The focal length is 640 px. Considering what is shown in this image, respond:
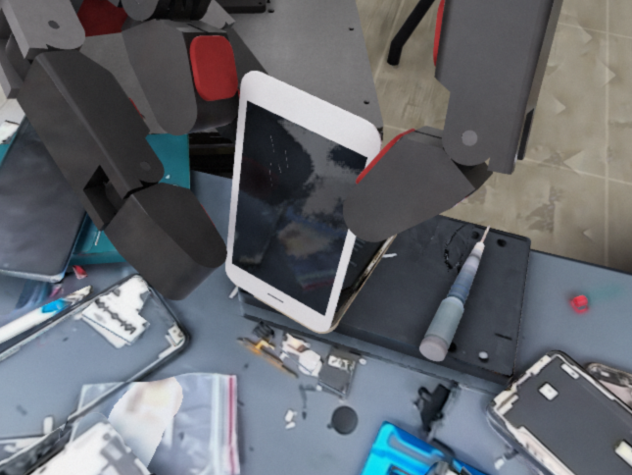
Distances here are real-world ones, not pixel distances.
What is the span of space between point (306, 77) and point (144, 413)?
2.590 ft

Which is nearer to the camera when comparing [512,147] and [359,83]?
[512,147]

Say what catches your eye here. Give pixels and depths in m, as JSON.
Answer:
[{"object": "blue holder", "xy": [384, 449], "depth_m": 0.370}, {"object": "grey screwdriver", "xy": [432, 344], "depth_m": 0.385}, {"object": "disassembled phone", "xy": [574, 436], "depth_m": 0.376}]

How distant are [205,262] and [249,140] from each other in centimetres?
6.7

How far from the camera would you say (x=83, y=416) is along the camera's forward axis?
36.8 cm

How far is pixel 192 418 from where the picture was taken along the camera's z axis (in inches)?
14.63

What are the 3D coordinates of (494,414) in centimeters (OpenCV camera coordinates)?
(10.6, 10.5, 38.5)

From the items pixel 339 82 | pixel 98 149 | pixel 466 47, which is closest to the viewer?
pixel 466 47

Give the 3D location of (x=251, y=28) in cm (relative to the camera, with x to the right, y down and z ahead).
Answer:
(-11.6, -37.4, 113.4)

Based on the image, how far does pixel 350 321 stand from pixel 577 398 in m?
0.144

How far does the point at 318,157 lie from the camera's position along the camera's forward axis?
0.313 meters

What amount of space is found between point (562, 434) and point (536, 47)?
0.245 metres

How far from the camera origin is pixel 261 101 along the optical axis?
1.021 feet

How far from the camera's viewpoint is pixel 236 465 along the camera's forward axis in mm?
358

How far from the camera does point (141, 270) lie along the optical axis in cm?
33.7

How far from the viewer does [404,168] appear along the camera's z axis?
0.258 metres

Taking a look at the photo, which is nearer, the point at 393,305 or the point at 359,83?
the point at 393,305

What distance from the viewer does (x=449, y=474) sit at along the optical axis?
36.0cm
